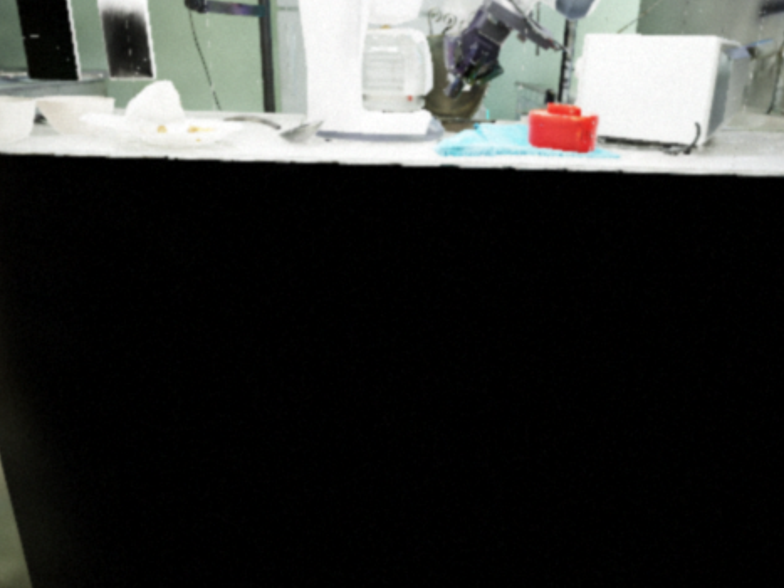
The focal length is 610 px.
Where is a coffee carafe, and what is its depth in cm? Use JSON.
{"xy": [395, 52], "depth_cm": 104.8}
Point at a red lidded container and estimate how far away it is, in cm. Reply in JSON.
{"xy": [571, 130], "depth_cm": 101.4}
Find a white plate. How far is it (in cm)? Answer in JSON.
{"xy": [207, 136], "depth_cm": 96.3}
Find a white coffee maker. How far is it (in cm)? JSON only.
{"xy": [331, 42], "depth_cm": 101.5}
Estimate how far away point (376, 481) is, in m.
1.125
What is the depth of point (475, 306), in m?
1.005
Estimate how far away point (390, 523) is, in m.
1.159
